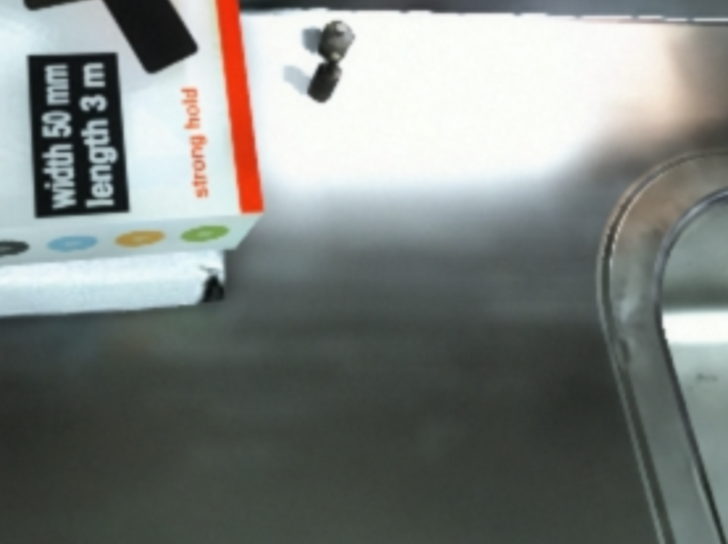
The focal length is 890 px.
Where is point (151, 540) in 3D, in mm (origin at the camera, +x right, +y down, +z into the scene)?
(-91, 114, 376)

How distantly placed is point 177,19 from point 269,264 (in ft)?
0.429

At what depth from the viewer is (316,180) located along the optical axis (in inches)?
18.26

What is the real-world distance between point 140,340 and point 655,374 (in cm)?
25.4

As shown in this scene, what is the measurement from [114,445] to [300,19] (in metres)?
0.259

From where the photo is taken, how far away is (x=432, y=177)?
485mm

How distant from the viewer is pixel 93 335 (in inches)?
15.69

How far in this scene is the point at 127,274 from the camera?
39.1 centimetres

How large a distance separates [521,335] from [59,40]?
265mm

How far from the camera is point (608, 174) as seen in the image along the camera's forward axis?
1.702 feet

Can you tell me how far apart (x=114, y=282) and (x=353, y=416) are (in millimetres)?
127

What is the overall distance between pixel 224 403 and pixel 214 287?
0.054m

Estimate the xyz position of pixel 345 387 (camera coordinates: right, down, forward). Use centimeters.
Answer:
(-1.1, 5.4, 42.7)

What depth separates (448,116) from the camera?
503mm

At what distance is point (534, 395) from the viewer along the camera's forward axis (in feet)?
1.494

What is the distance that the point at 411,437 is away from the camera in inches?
16.86

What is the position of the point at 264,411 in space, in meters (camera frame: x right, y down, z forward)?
(-0.047, 0.064, 0.411)

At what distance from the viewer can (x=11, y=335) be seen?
1.269ft
